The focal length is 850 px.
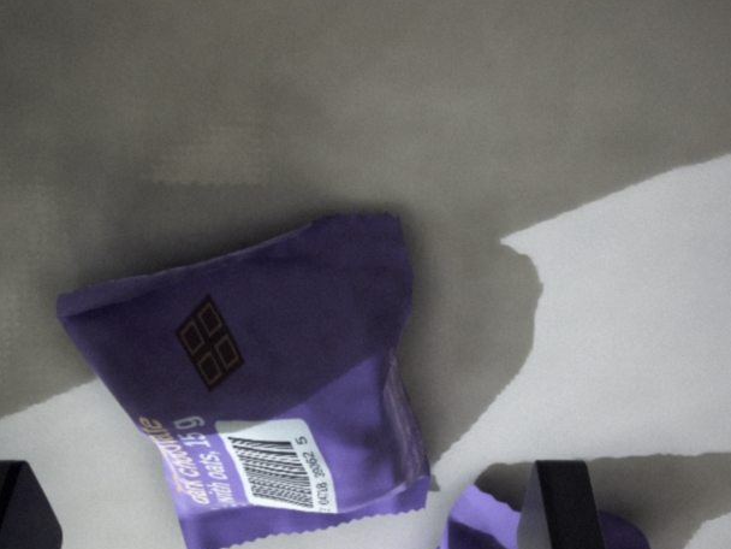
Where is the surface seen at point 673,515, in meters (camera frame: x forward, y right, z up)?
(0.178, 0.065, -0.051)

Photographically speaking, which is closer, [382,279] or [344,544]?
[382,279]

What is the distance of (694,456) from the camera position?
164 millimetres

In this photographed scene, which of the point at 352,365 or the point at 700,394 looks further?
the point at 700,394

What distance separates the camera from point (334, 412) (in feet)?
0.400

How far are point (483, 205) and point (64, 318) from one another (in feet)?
0.201

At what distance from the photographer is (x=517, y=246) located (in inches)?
4.92

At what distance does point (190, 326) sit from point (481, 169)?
0.046 meters

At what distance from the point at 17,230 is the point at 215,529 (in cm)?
7.2

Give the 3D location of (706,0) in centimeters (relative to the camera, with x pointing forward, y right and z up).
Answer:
(10.0, 4.0, 3.2)

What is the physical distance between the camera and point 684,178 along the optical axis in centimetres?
11.8

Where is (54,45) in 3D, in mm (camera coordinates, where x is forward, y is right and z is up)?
(100, -37, 27)

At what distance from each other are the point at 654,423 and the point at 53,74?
11.7 cm

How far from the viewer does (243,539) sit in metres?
0.164

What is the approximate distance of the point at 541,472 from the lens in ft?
0.359

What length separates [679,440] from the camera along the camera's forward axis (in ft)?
0.524

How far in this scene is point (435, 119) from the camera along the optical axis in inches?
4.32

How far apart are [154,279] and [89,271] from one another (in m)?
0.015

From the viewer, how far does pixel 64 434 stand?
0.150 meters

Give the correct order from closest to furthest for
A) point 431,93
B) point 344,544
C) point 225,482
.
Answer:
point 431,93 < point 225,482 < point 344,544

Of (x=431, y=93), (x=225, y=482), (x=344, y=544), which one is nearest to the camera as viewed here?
(x=431, y=93)

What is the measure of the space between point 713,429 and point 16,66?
0.434 feet

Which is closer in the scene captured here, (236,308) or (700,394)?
(236,308)
